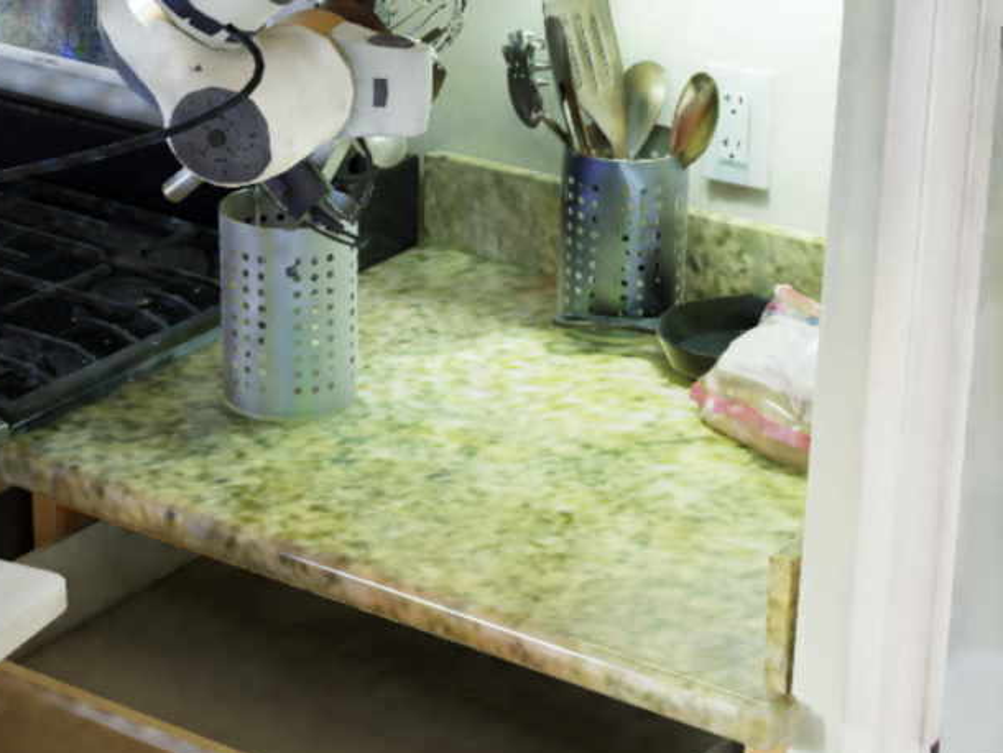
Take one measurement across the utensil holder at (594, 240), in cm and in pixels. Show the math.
Physical size ≈ 11.8 cm
Edges: (561, 219), (687, 223)
Size in the image = √((687 − 561)² + (223 − 219)²) = 126 px
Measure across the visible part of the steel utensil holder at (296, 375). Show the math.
Physical size ≈ 11.8 cm
Edges: (222, 304), (356, 304)
Size in the image = 356 − 222 = 134 px
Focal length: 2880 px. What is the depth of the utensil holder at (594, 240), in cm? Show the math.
Depth = focal length × physical size ÷ size in the image = 2880 × 11.8 ÷ 126 = 269.7 cm
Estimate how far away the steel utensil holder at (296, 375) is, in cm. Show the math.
Depth = focal length × physical size ÷ size in the image = 2880 × 11.8 ÷ 134 = 253.6 cm
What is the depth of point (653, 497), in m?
2.40
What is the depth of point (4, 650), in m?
2.06
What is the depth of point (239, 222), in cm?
247.6
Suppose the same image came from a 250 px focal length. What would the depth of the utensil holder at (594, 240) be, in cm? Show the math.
Depth = focal length × physical size ÷ size in the image = 250 × 11.8 ÷ 126 = 23.4 cm
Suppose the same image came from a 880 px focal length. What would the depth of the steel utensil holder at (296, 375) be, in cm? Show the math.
Depth = focal length × physical size ÷ size in the image = 880 × 11.8 ÷ 134 = 77.5 cm
